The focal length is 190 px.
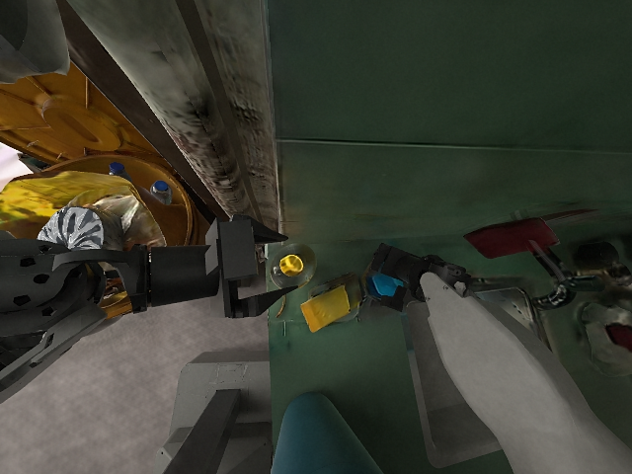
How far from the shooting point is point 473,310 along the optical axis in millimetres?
239

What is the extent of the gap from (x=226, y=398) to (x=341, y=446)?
93.9 centimetres

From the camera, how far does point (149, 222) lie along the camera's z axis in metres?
0.51

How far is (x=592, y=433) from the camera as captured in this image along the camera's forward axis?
6.48 inches

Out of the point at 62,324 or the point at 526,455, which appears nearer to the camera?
the point at 62,324

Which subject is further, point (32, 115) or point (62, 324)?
point (32, 115)

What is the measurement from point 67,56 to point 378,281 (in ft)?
1.81

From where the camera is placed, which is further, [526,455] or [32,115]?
[32,115]

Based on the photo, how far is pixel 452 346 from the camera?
0.25 meters

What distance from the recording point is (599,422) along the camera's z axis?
0.18m

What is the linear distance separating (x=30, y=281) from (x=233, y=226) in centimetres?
12.3

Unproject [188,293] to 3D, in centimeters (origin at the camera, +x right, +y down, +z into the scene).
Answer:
(-12.1, 5.4, 18.5)

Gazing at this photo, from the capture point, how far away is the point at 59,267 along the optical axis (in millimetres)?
129

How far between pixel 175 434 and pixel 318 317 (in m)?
1.06

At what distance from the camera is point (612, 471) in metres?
0.15

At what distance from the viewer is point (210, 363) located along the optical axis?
1.02 metres

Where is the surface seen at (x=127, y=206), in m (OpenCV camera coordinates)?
(-0.490, -0.078, 0.507)
